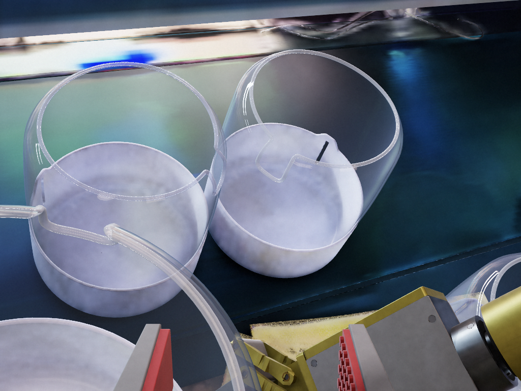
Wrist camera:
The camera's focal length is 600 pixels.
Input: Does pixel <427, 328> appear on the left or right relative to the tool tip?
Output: right
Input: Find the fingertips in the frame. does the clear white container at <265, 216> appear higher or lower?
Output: higher
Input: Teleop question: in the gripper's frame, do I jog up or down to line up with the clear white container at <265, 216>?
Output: down
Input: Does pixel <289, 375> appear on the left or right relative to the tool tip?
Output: right
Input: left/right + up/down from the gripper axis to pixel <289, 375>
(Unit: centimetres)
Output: right by 2.0cm / down by 12.2cm
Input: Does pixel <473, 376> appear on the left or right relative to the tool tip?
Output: right
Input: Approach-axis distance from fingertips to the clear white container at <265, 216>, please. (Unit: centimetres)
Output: 38.0cm
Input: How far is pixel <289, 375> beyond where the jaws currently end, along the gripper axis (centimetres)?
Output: 16.0cm
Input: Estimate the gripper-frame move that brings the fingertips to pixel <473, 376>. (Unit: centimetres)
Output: right by 11.5cm / down by 8.5cm / forward by 10.7cm
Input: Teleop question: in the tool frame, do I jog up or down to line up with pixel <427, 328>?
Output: down
